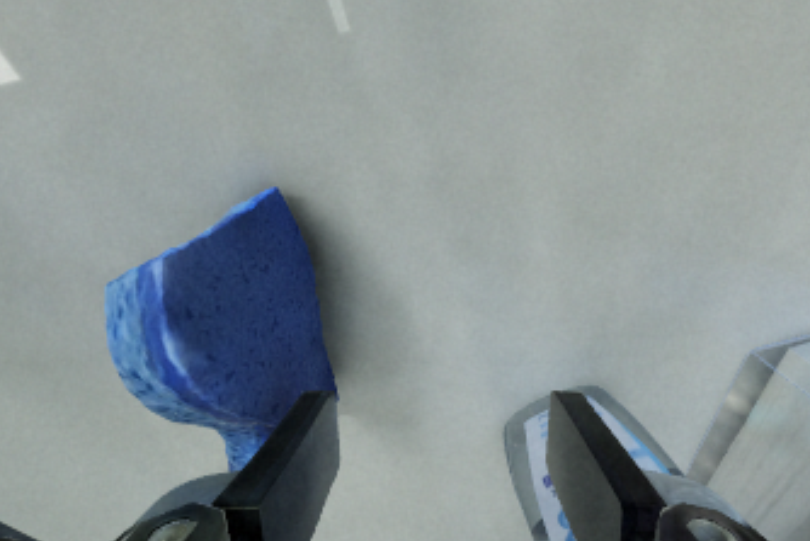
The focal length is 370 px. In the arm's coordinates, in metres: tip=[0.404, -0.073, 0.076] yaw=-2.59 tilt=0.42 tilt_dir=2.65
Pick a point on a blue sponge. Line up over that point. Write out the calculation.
Blue sponge: pixel (246, 357)
Where the gripper would land: (398, 261)
Gap right in the image ≈ -0.051 m
Gap up in the image ≈ 0.005 m (as if seen from straight overhead; perspective puts the point's pixel below the landing spot)
Image right, in the arm's axes = (cos(yaw), sin(yaw)) = (cos(-2.59), sin(-2.59)) = (-0.852, -0.524)
Image up, in the arm's axes = (-sin(yaw), cos(yaw)) = (0.524, -0.852)
Move = gap right × image right + gap up × image up = -0.051 × (-0.852, -0.524) + 0.005 × (0.524, -0.852) = (0.046, 0.022) m
New position = tip + move = (0.404, -0.073) + (0.046, 0.022) = (0.450, -0.051) m
Distance to move = √(0.046² + 0.022²) = 0.051 m
Lined up already (within 0.02 m)? 0.051 ≥ 0.02, so no
